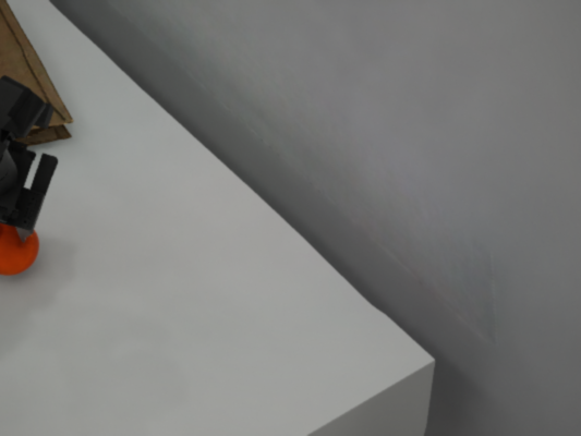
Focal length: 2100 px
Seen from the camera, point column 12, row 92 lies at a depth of 8.1 ft.
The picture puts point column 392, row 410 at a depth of 8.8 ft.
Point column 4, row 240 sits 8.7 ft from the camera.
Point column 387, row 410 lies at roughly 8.7 ft from the camera.
